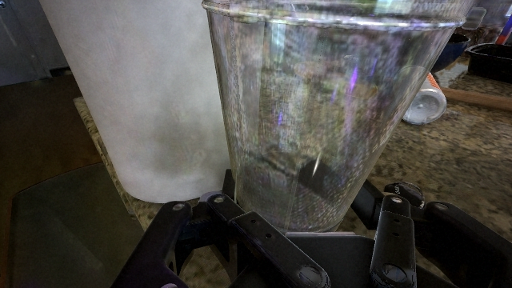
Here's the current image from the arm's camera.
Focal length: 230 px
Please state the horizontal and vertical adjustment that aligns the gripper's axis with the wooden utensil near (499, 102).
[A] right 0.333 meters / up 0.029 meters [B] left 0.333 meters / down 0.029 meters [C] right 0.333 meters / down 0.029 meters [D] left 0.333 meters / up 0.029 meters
A
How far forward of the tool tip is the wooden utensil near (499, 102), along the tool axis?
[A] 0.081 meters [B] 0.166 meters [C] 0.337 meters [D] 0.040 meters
B
